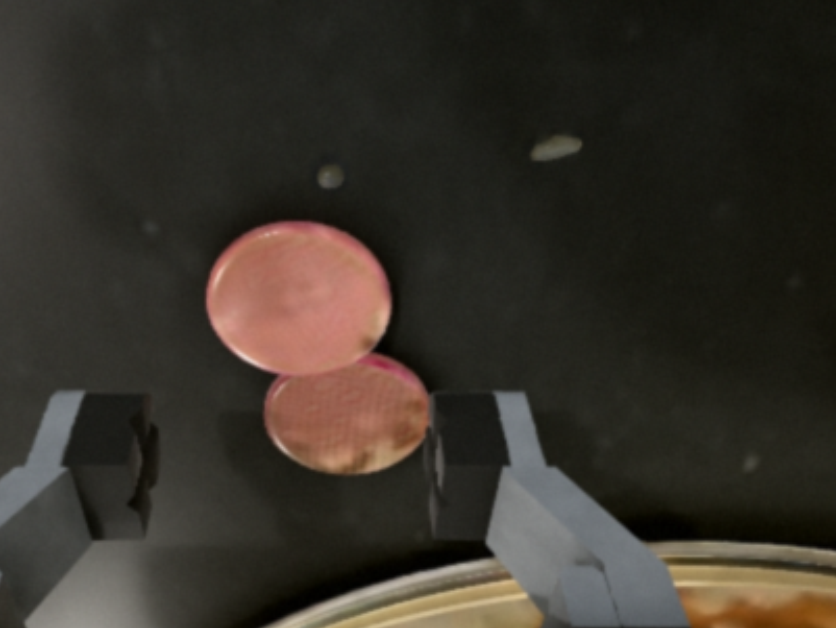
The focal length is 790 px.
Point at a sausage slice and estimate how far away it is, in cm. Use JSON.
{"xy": [278, 322], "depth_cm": 14.8}
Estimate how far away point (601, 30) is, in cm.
11.7
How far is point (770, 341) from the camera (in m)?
0.15
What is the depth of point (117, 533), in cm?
12.2
